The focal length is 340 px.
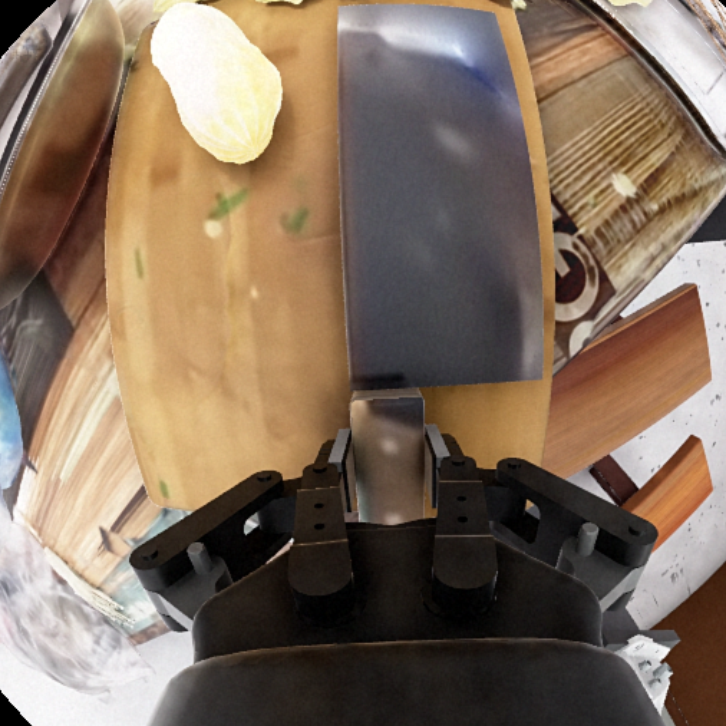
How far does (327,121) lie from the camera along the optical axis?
143 millimetres

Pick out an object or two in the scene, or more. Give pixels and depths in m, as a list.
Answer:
- cleaver (422,248): 0.132 m
- clear plastic bag (112,649): 0.243 m

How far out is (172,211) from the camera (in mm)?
157

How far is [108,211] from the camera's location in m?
0.159

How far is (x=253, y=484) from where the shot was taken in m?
0.103

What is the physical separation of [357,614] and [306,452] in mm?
130

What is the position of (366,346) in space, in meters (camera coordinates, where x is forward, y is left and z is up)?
(0.139, -0.001, 0.007)

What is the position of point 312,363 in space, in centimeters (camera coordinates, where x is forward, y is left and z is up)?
(16.8, 2.5, 0.0)

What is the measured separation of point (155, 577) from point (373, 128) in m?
0.173

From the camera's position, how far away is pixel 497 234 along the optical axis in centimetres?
12.9

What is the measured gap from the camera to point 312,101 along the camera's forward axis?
141 millimetres

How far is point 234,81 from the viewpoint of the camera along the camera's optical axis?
10.0 cm

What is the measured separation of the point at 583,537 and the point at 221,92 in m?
0.188

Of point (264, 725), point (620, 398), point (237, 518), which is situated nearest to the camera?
point (264, 725)

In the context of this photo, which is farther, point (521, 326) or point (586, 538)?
point (521, 326)

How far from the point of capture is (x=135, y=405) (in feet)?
0.596

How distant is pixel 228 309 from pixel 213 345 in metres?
0.021

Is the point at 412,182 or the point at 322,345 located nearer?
the point at 412,182
